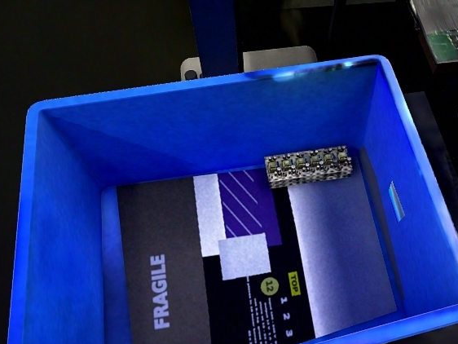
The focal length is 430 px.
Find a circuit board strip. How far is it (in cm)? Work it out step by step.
Pixel: (340, 156)
Edges: (266, 169), (350, 157)
Apparent size = sqrt((350 - 266)**2 + (169 - 157)**2) = 85 px
Physical size ~ 20.1 cm
Distance from the camera = focal length * physical size / apparent size = 430 * 20.1 / 85 = 101.7 cm
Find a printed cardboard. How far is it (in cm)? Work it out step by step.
Pixel: (281, 263)
Edges: (126, 289), (382, 257)
Apparent size = sqrt((382 - 126)**2 + (289 - 257)**2) = 258 px
Physical size ~ 57.4 cm
Distance from the camera = focal length * physical size / apparent size = 430 * 57.4 / 258 = 95.7 cm
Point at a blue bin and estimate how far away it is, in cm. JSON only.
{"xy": [59, 214], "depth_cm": 76.6}
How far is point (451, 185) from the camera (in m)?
0.892
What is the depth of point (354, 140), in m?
1.055
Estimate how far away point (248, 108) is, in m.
0.859
